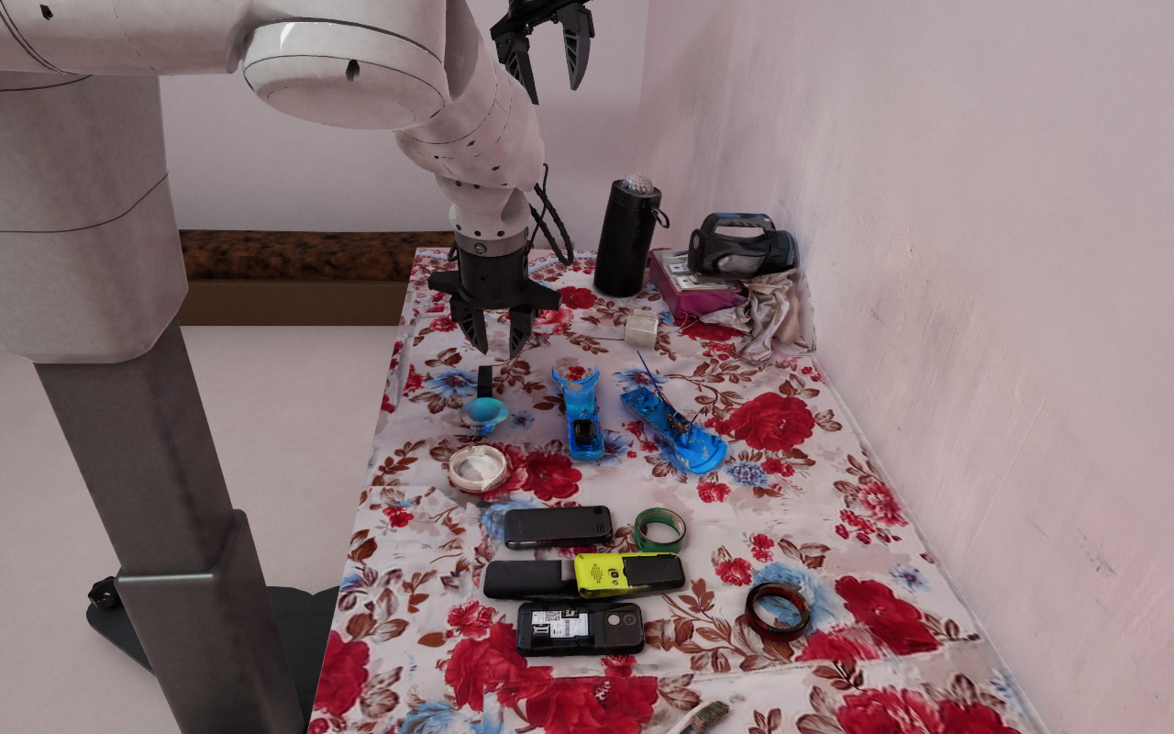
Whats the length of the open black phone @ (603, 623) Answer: Approx. 10.9 cm.
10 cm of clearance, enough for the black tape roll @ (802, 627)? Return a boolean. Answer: True
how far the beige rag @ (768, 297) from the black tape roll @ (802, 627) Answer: Approx. 54.3 cm.
